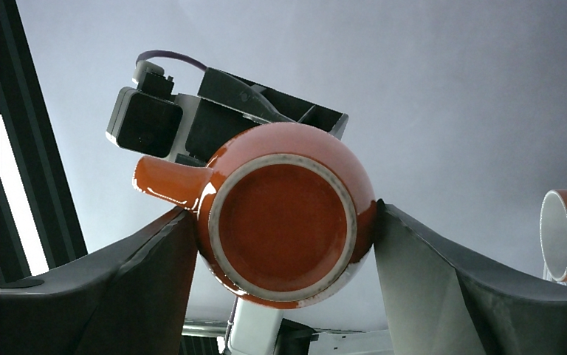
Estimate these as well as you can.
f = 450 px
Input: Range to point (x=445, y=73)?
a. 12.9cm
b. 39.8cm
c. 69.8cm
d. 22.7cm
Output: c
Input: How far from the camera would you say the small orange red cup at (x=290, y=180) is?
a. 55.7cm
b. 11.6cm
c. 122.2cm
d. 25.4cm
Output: b
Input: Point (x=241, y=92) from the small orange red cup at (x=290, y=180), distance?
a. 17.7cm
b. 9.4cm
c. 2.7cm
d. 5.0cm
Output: a
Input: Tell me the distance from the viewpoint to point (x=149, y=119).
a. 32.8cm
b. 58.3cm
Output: a
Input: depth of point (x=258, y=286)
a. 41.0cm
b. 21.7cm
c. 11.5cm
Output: c
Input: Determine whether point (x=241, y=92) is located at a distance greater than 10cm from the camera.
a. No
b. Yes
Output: b
